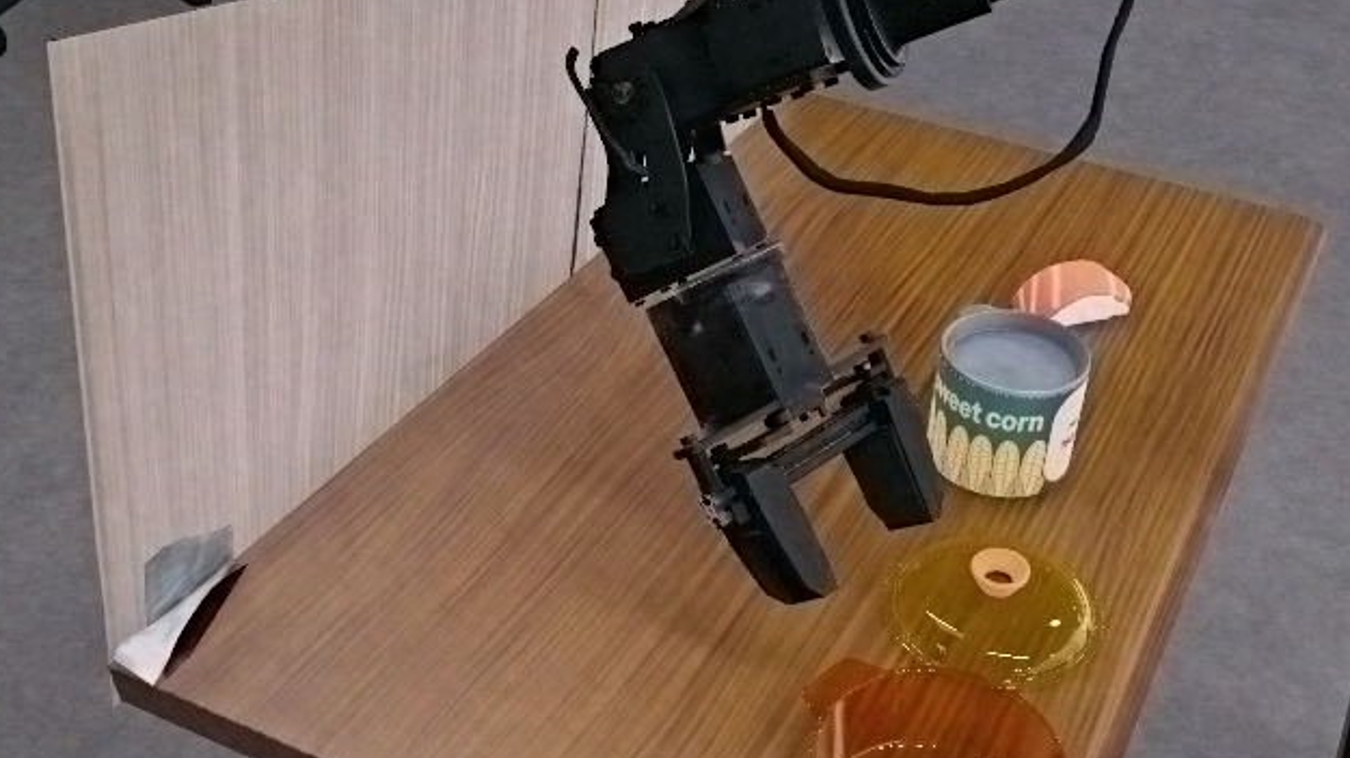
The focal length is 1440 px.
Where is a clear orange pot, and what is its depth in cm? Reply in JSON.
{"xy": [957, 746], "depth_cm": 52.0}
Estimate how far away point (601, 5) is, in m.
0.699
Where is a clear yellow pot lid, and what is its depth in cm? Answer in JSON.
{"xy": [940, 594], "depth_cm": 56.3}
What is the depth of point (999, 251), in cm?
80.0
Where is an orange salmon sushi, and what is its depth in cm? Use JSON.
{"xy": [1089, 286], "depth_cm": 73.3}
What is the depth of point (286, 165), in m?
0.535
